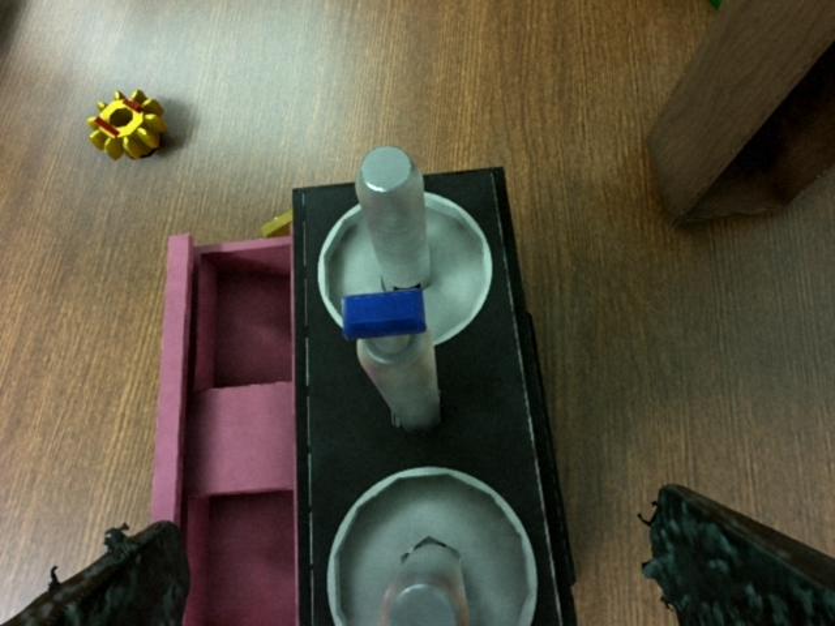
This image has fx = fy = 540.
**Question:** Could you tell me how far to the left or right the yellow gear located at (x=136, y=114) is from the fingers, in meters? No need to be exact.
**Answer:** 0.14 to the left

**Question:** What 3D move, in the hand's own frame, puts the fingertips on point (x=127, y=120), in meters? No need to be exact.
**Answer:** 0.15 to the left, 0.06 up, 0.24 forward

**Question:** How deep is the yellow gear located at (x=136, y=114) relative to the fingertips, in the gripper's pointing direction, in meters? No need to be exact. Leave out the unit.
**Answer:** 0.23

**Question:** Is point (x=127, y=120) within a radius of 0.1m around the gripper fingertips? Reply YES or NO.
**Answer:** NO.

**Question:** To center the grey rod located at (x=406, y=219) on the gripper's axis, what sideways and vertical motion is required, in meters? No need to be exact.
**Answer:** 0.00 to the left, 0.05 up

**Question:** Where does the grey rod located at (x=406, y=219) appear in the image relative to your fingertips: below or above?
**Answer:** Above.

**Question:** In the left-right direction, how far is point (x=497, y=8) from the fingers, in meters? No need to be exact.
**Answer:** 0.06 to the right

